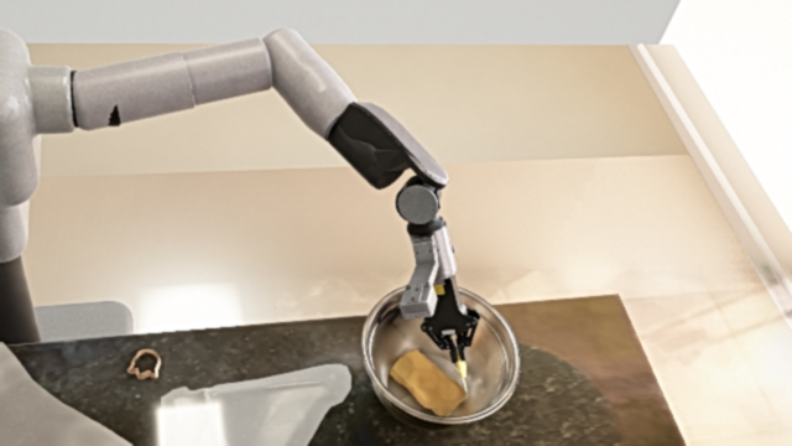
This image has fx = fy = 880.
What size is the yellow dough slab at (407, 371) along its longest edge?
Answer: 0.12 m
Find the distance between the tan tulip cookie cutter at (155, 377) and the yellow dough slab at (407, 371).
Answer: 0.41 m
